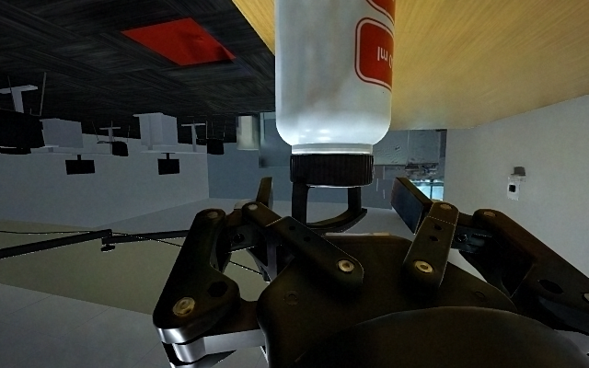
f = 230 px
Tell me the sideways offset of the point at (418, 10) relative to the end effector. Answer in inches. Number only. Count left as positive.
-6.4
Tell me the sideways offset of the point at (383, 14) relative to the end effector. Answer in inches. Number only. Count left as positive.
-1.2
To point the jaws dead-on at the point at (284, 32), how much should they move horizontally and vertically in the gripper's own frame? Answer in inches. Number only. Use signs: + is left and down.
1.3, -3.9
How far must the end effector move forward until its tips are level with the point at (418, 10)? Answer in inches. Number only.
10.0
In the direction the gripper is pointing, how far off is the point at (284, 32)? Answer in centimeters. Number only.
2.8
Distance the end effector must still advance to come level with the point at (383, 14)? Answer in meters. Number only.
0.019
